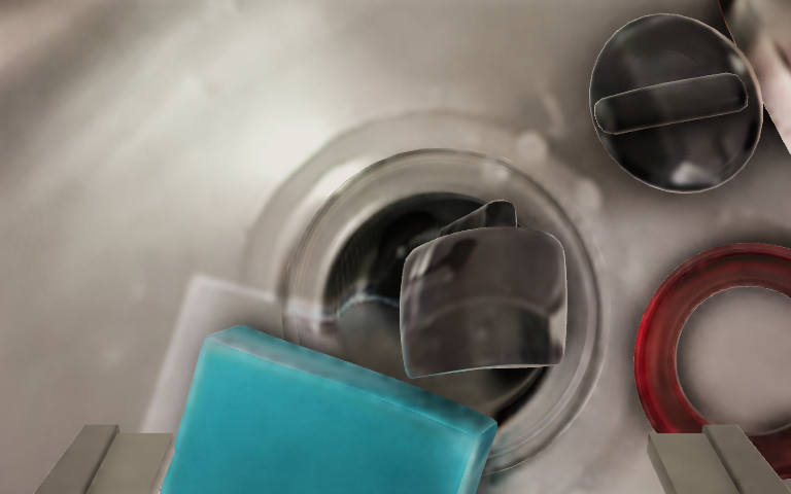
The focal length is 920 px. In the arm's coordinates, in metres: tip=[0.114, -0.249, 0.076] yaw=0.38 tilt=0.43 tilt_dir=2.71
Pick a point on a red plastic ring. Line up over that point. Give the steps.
Red plastic ring: pixel (655, 338)
Where the gripper would land: (518, 363)
Error right in the picture ≈ 0.031 m
Error up in the picture ≈ 0.004 m
Picture right, in the arm's axes = (cos(yaw), sin(yaw)) = (cos(0.38), sin(0.38)) = (0.929, 0.371)
Picture up, in the arm's axes = (-sin(yaw), cos(yaw)) = (-0.371, 0.929)
Move = error right × picture right + error up × picture up = 0.031 × (0.929, 0.371) + 0.004 × (-0.371, 0.929) = (0.027, 0.015) m
Goal = tip + move = (0.114, -0.249) + (0.027, 0.015) = (0.141, -0.234) m
Length of the move = √(0.027² + 0.015²) = 0.031 m
Lined up already (within 0.02 m)? 0.031 ≥ 0.02, so no
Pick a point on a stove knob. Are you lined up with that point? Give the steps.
Stove knob: pixel (678, 93)
Where the gripper would land: (518, 363)
Error right in the picture ≈ 0.036 m
Error up in the picture ≈ 0.062 m
Picture right, in the arm's axes = (cos(yaw), sin(yaw)) = (cos(0.38), sin(0.38)) = (0.929, 0.371)
Picture up, in the arm's axes = (-sin(yaw), cos(yaw)) = (-0.371, 0.929)
Move = error right × picture right + error up × picture up = 0.036 × (0.929, 0.371) + 0.062 × (-0.371, 0.929) = (0.010, 0.071) m
Goal = tip + move = (0.114, -0.249) + (0.010, 0.071) = (0.124, -0.178) m
Length of the move = √(0.010² + 0.071²) = 0.072 m
Lined up (within 0.02 m)? 0.072 ≥ 0.02, so no
